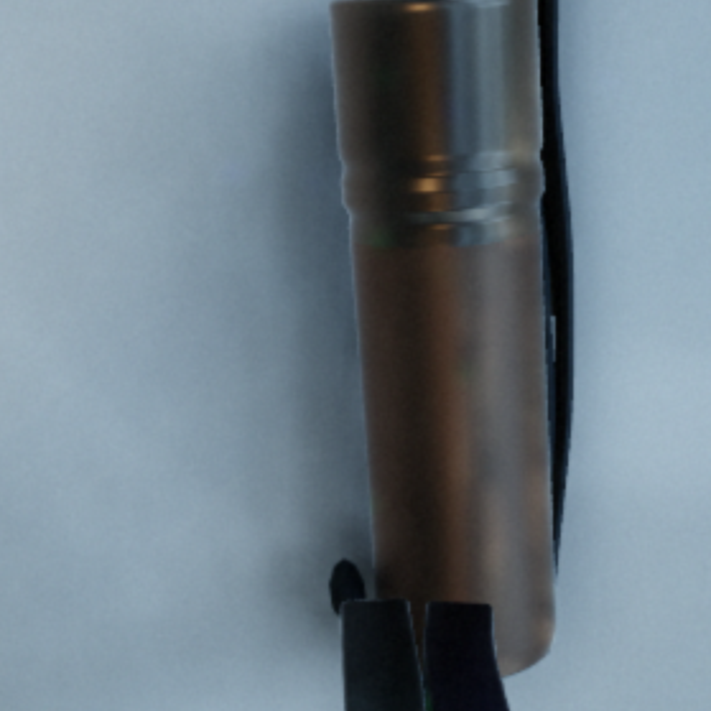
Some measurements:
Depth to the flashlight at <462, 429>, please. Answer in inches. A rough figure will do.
8 inches
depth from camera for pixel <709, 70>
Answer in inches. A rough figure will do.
9 inches
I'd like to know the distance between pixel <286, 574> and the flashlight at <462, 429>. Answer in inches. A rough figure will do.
2 inches
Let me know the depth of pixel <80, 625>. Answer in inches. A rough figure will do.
10 inches
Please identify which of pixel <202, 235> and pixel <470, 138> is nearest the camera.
pixel <470, 138>
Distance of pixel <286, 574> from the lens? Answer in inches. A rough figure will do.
10 inches
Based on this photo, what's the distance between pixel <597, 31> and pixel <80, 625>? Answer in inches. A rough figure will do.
5 inches
